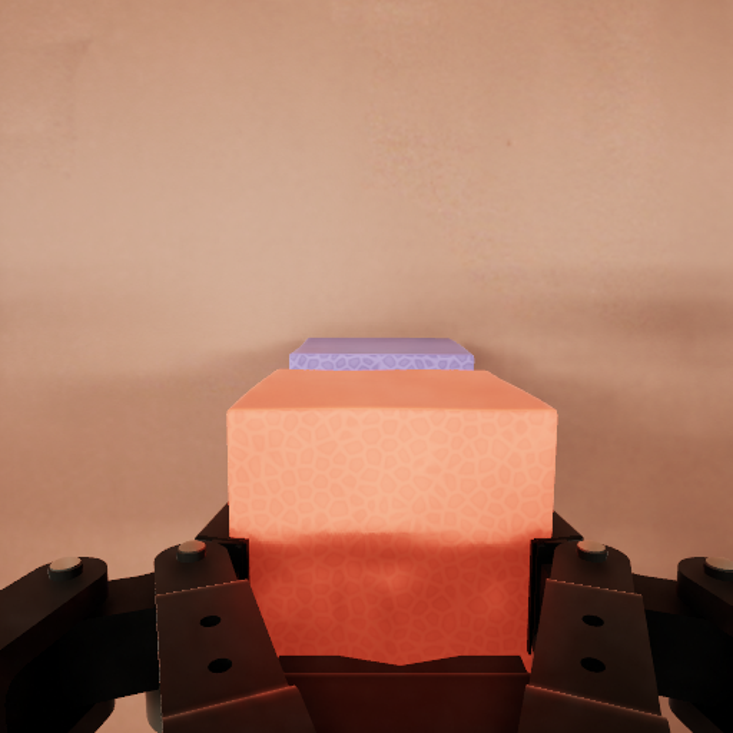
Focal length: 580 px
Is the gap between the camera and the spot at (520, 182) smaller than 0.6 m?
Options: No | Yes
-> Yes
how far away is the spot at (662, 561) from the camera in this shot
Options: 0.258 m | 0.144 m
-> 0.258 m
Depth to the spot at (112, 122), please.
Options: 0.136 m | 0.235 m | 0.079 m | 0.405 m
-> 0.235 m
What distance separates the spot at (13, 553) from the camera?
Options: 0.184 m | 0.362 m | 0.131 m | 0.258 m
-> 0.258 m
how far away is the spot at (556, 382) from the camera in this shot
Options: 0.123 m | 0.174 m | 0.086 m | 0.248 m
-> 0.248 m
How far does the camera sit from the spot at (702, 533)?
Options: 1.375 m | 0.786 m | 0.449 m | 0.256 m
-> 0.256 m
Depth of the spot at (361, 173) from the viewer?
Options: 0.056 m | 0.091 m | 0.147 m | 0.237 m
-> 0.237 m
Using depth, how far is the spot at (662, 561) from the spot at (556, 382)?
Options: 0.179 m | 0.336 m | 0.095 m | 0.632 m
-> 0.095 m
